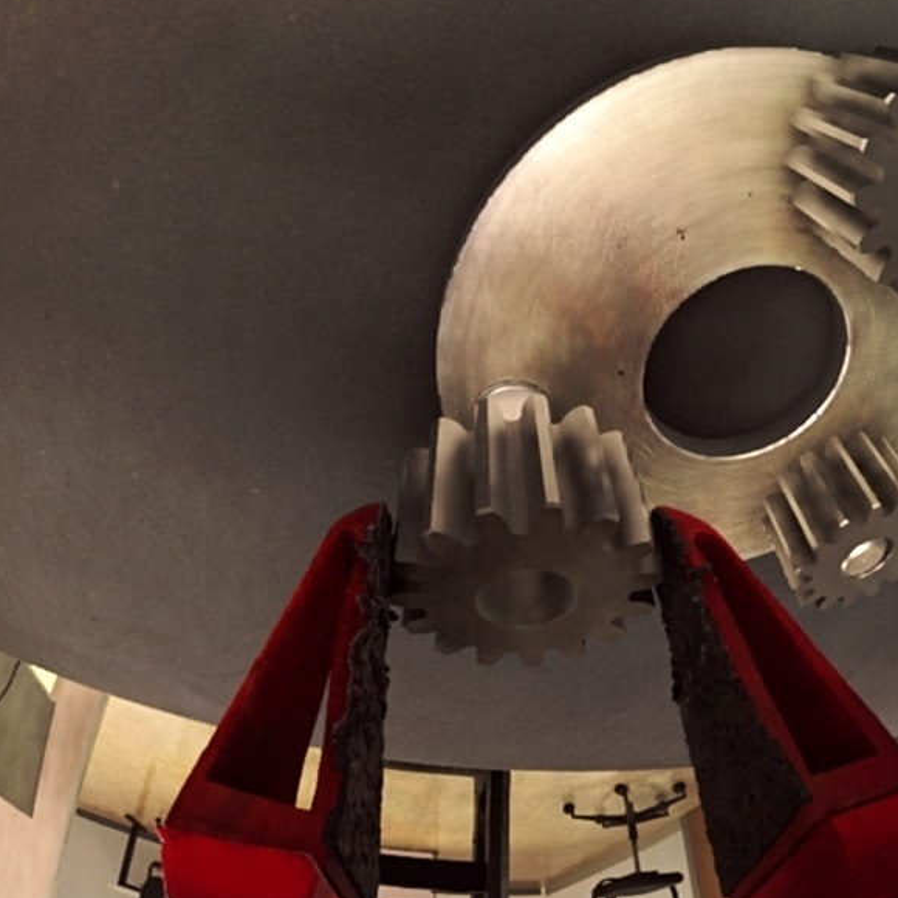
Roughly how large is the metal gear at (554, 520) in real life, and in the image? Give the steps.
Real span ≈ 3.8 cm
Edge pixels: (390, 567), (643, 496)
Apparent span = √((643 - 390)² + (567 - 496)²) = 263 px
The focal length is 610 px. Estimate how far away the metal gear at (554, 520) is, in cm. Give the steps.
Distance = focal length · real span / apparent span = 610 · 3.8 / 263 = 8.8 cm
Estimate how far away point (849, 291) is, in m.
0.12
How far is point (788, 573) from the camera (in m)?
0.13
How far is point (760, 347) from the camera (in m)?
0.13
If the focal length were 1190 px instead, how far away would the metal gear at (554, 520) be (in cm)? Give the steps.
Distance = focal length · real span / apparent span = 1190 · 3.8 / 263 = 17.2 cm
